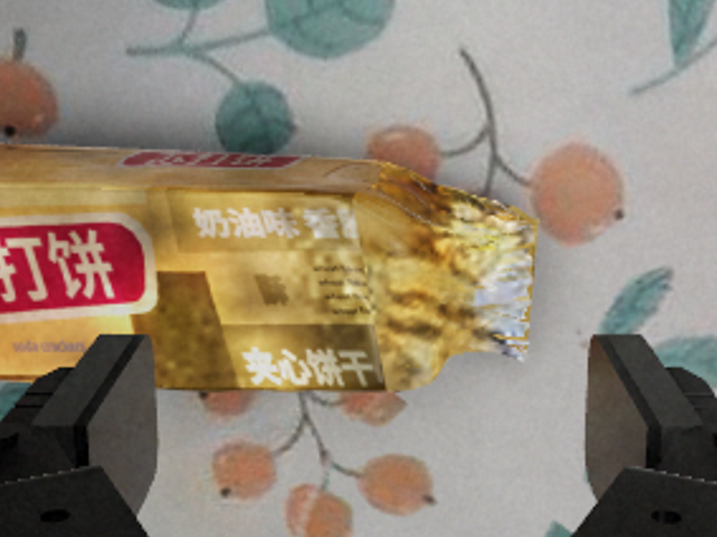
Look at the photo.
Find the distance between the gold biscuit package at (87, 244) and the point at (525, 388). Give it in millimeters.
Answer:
138 millimetres.
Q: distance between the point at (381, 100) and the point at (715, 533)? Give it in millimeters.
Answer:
251 millimetres.
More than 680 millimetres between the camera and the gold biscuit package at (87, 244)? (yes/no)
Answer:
No.
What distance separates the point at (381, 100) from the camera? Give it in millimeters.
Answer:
338 millimetres.
